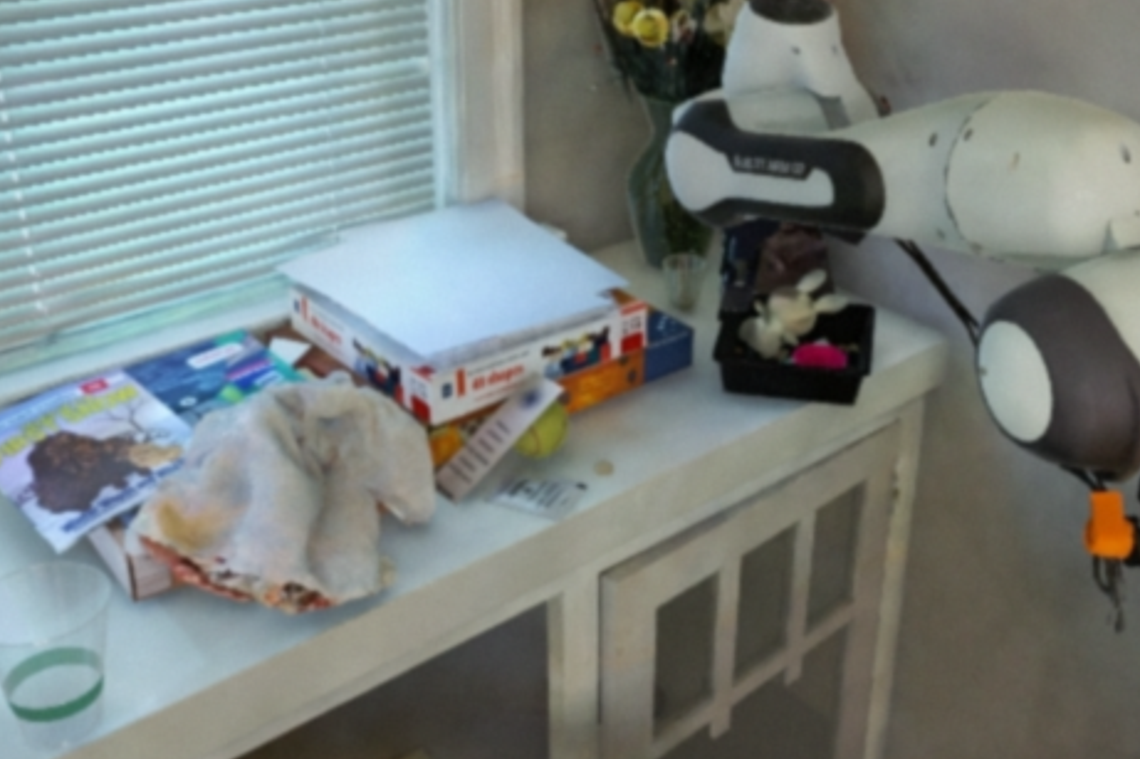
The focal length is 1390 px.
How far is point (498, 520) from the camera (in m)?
1.283
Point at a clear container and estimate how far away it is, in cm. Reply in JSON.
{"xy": [43, 624], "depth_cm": 101.7}
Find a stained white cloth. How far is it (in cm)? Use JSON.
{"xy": [268, 500], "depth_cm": 111.2}
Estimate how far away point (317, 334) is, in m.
1.447
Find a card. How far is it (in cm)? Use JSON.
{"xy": [463, 475], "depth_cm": 132.1}
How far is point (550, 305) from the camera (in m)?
1.418
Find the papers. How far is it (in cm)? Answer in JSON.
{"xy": [485, 270], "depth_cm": 148.2}
